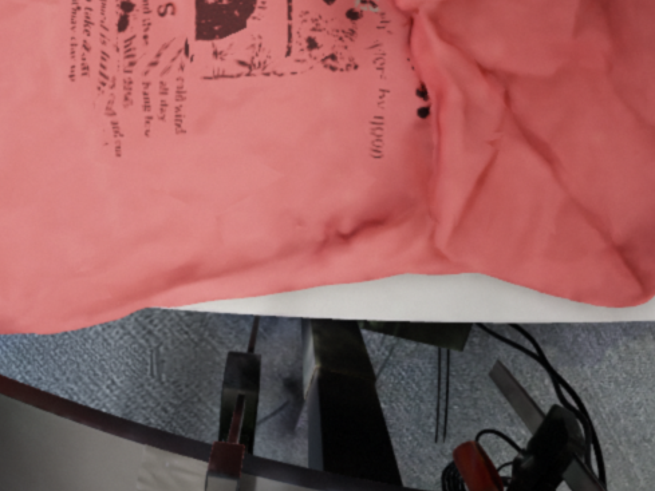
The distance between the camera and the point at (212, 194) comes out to 0.272 metres.
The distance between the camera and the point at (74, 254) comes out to 0.271 metres.
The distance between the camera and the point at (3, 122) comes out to 0.253 metres.
